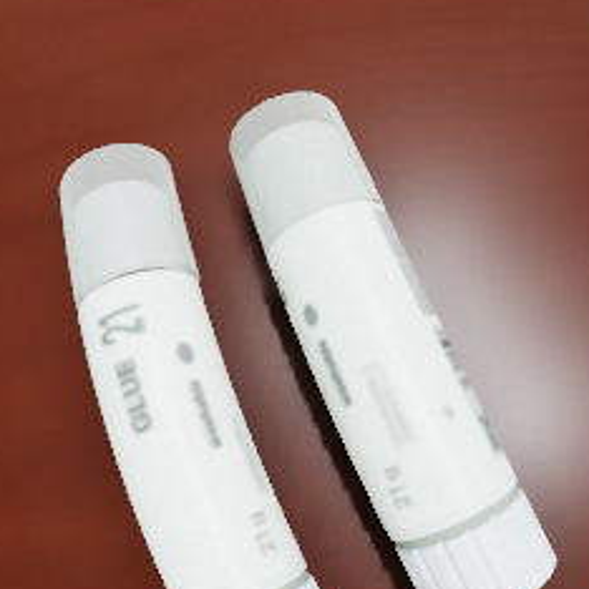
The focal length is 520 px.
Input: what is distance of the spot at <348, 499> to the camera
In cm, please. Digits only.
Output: 9.2
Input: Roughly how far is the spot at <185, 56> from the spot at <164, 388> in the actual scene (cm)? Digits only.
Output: 9.1
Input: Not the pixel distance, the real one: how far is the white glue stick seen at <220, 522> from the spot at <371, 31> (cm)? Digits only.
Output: 12.1
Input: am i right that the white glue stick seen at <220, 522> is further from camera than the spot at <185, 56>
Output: no
